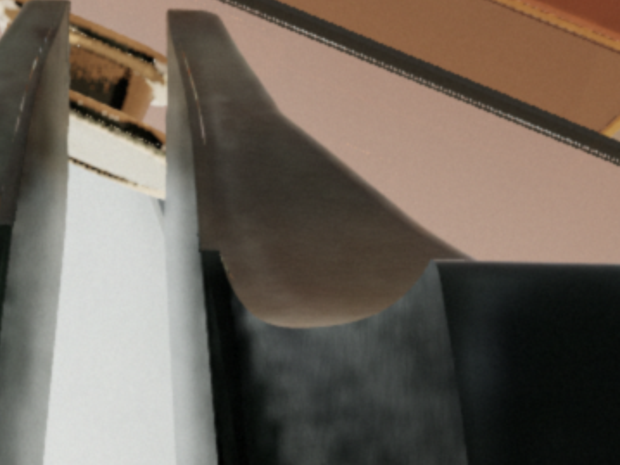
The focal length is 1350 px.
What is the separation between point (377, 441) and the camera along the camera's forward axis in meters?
0.045

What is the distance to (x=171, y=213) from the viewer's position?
5.39 inches

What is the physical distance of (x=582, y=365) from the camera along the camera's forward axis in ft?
0.122

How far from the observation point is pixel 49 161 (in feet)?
0.399

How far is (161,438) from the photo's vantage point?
1.134 feet

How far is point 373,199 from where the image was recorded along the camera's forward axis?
9.5 centimetres

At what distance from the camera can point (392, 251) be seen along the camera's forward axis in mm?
84

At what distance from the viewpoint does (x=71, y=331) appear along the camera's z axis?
349 millimetres
